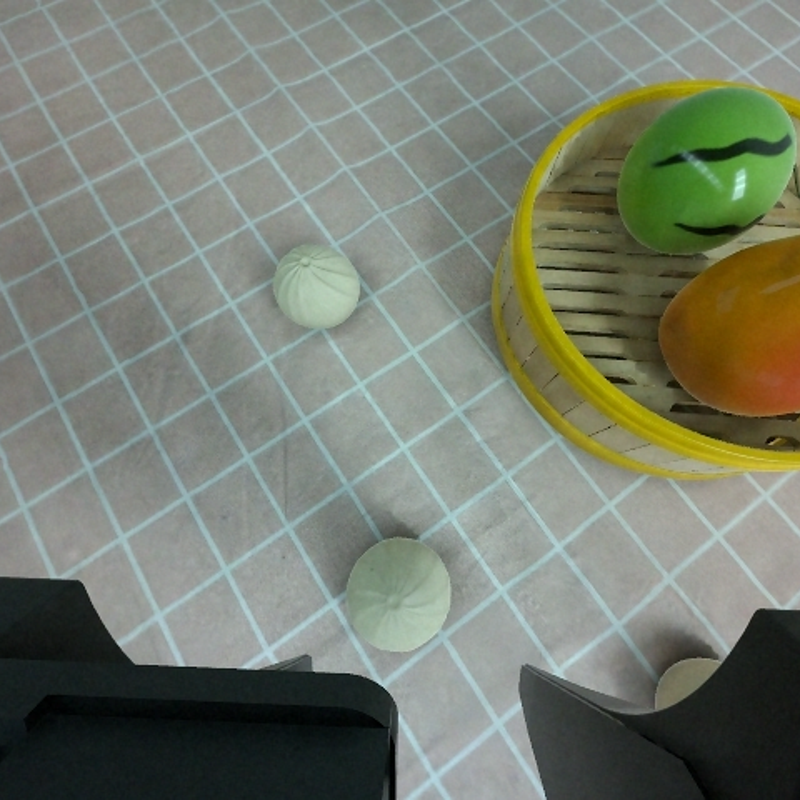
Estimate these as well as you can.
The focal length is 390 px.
how much up/down does the arm need to go, in the gripper frame, to face the green toy watermelon located at [702, 152] straight on
Answer in centimetres. Answer in a sentence.
It's 18.9 cm up.
how much up/down does the arm need to go, in the gripper frame, to face point [227, 477] straight on
Answer in centimetres. Answer in a sentence.
It's 2.5 cm up.
how much up/down does the arm need to go, in the gripper frame, to face point [154, 447] straight on
Answer in centimetres. Answer in a sentence.
It's 4.1 cm up.
Lateral offset, tool tip to the green toy watermelon located at [702, 152] (centimetres)? Tell me briefly.
Probably 12.6 cm to the right.
right shift needed to reach point [784, 607]? Write 1 for yes and 0 for no.
1
Along the direction of approach, how far does point [784, 607] lie ahead of the tips (centimetres)? Tell me briefly.
7.0 cm or so.
How far is point [154, 447] laterally from where the fingertips are (centimetres)? Tell me briefly.
From here, 15.8 cm to the left.
Robot self-check: advance 4 cm in gripper direction; still short of the green toy watermelon located at [702, 152]? Write 1 for yes and 0 for no.
1
